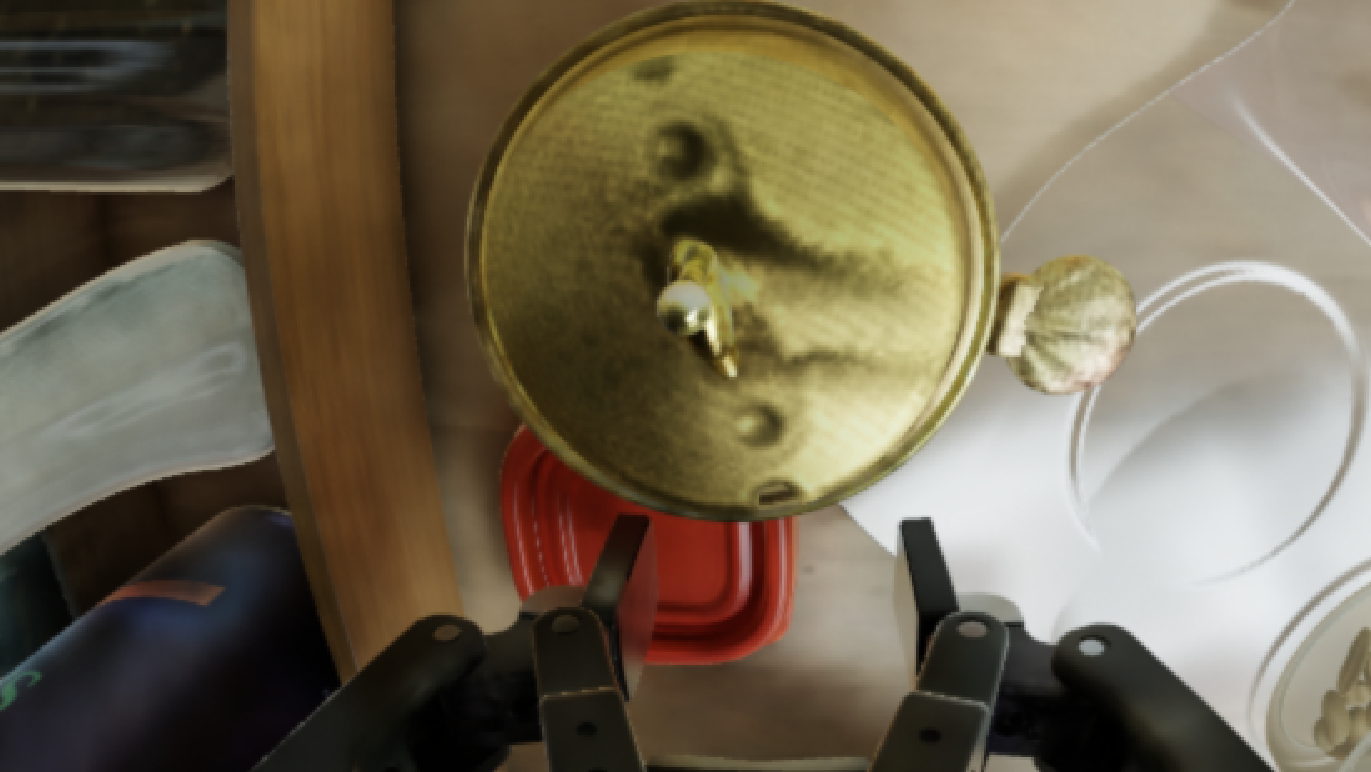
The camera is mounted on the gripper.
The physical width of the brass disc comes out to 6 cm.
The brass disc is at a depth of 10 cm.
